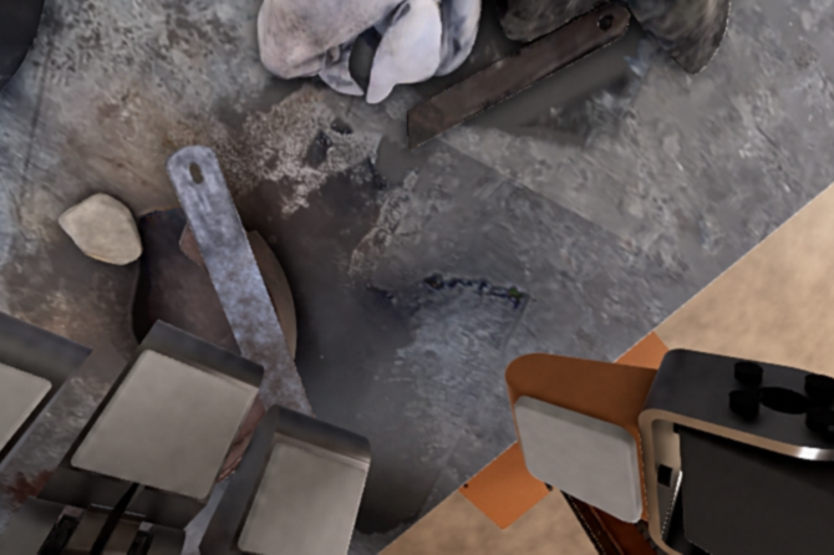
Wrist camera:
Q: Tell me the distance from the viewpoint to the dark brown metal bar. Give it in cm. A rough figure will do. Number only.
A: 23
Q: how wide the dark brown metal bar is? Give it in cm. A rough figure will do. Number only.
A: 2
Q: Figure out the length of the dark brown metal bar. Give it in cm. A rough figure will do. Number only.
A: 15
